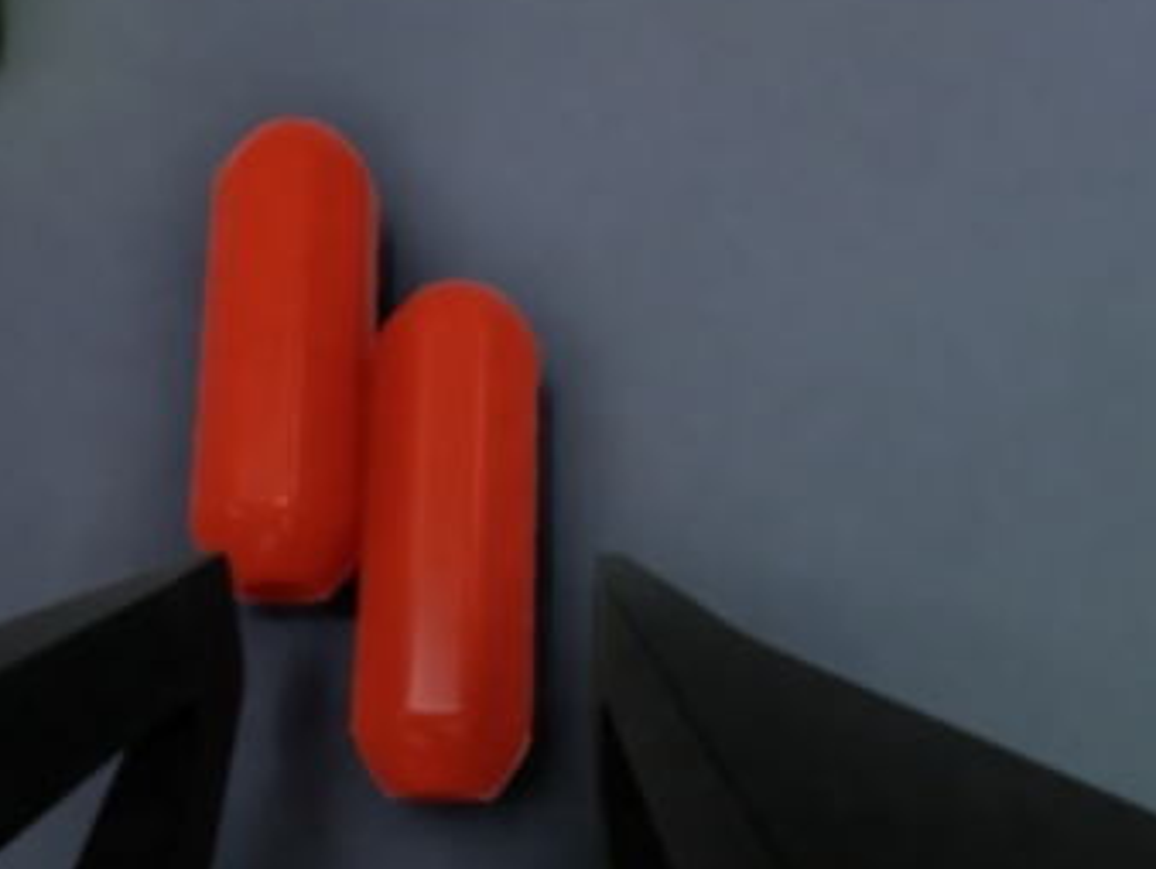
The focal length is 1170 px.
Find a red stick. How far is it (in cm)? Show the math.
Location: (470, 391)
Edges: (440, 800), (450, 281)
Span in pixels = √((450 − 440)² + (800 − 281)²) = 519 px
True span ≈ 5.4 cm
Distance = focal length × true span ÷ span in pixels = 1170 × 5.4 ÷ 519 = 12.2 cm
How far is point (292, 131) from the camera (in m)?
0.130
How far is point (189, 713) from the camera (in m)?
0.094
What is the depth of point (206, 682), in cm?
9.7
